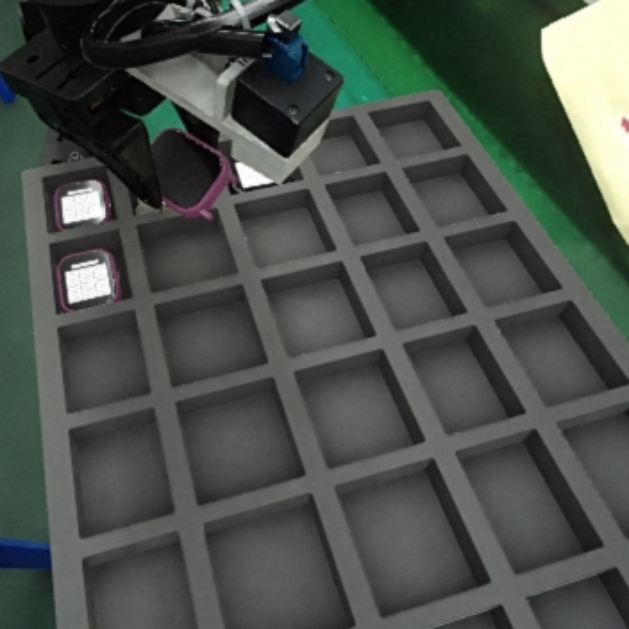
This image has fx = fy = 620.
How far is the surface at (243, 54) from the purple watch at (186, 176)?
Answer: 139 millimeters
the depth at the surface at (243, 54)?
Answer: 198 millimeters
Distance of the purple watch at (186, 176) from the lens?
Answer: 329 millimeters
Is the surface at (370, 522) farther from the camera than the surface at (520, 217), or is it the other way around?
Answer: the surface at (520, 217)
Determine the distance from the surface at (520, 217) to the surface at (619, 165).
Answer: 89 millimeters
How far from the surface at (488, 208) is the surface at (495, 601)?
Answer: 270 millimeters
please estimate depth for the surface at (268, 383)
Answer: 388 millimeters
Let me know the depth of the surface at (495, 601).
Answer: 335 millimeters
